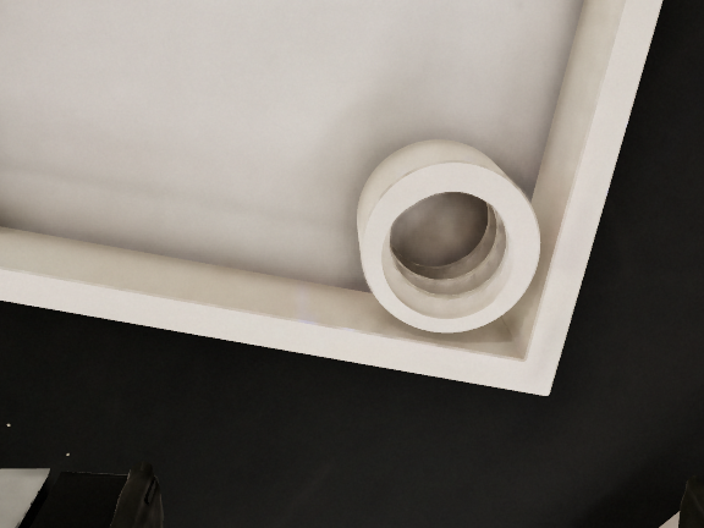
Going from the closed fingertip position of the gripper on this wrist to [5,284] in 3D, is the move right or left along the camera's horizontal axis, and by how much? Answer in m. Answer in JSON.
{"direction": "left", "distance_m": 0.069}

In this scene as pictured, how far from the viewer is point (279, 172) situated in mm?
177

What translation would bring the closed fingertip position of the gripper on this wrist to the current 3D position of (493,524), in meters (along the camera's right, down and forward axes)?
(0.028, 0.037, 0.128)

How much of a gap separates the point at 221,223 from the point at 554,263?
2.64 inches

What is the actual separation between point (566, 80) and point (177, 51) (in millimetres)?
76

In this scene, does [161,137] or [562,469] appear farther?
[562,469]

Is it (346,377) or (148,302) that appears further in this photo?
(346,377)

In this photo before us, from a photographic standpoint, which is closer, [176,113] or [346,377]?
[176,113]

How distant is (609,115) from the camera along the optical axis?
0.152 metres

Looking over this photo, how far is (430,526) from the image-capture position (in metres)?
0.211

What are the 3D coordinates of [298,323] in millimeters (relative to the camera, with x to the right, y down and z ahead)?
(-10, 11, 162)

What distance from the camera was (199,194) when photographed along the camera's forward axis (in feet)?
0.584

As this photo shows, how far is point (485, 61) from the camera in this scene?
172 millimetres

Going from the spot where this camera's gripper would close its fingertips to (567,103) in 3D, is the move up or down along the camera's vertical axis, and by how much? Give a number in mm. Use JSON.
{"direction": "up", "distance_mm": 56}

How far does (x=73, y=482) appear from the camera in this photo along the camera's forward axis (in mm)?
75

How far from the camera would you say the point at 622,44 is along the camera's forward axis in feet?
0.487

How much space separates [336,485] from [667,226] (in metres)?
0.095

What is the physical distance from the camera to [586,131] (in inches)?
6.04

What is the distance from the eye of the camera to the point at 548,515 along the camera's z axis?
21.1cm

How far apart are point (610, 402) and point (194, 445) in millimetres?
96

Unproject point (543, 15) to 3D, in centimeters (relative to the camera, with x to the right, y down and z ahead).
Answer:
(3.7, -4.8, 16.9)

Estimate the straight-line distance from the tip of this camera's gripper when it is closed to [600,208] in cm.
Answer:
9.0

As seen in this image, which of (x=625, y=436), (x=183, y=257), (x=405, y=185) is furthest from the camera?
(x=625, y=436)

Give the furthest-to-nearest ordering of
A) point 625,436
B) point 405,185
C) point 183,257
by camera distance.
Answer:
point 625,436
point 183,257
point 405,185

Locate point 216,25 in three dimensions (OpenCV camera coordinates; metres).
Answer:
(-0.026, -0.046, 0.168)

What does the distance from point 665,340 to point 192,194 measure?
109 mm
